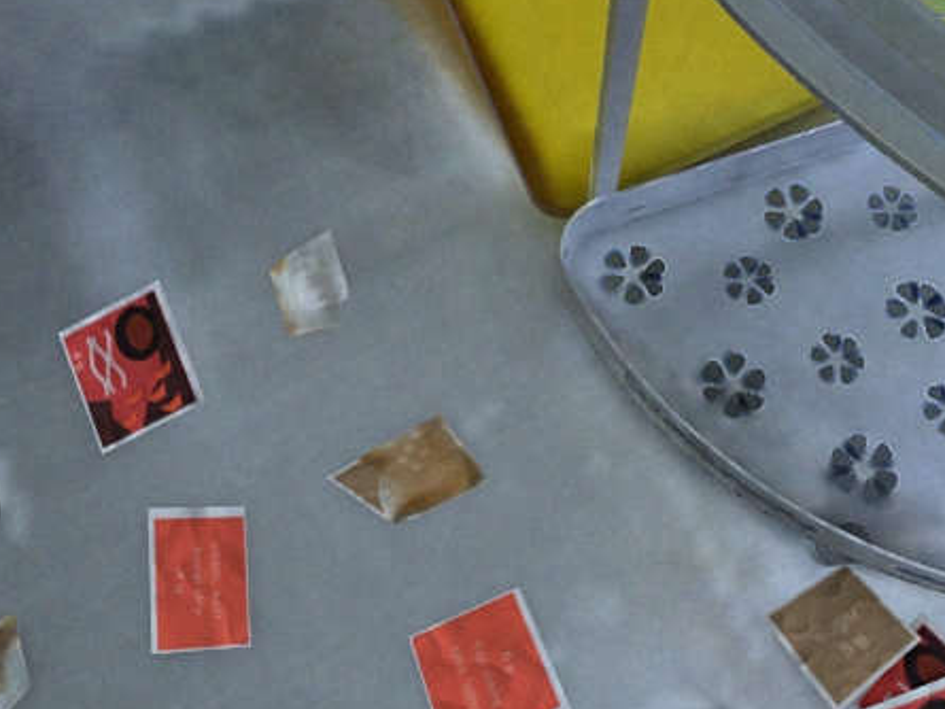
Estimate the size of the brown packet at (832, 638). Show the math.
Physical span: about 4.5 cm
Opposite edges: (798, 665), (883, 601)
Apparent span = sqrt((883 - 798)^2 + (665 - 601)^2) = 106 px
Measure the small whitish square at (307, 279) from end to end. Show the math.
Physical span: about 4.0 cm
Opposite edges: (299, 248), (322, 328)
Apparent span = sqrt((322 - 299)^2 + (328 - 248)^2) = 83 px
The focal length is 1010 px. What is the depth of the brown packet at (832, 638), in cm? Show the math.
Distance from the camera = focal length * physical span / apparent span = 1010 * 4.5 / 106 = 42.9 cm
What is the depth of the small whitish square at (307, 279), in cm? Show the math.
Distance from the camera = focal length * physical span / apparent span = 1010 * 4.0 / 83 = 48.7 cm
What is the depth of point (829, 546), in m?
0.40
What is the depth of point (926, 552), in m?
0.40
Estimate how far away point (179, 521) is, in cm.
42.8
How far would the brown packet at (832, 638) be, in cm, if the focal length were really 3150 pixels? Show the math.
Distance from the camera = focal length * physical span / apparent span = 3150 * 4.5 / 106 = 133.7 cm
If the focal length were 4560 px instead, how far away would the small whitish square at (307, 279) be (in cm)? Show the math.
Distance from the camera = focal length * physical span / apparent span = 4560 * 4.0 / 83 = 219.8 cm
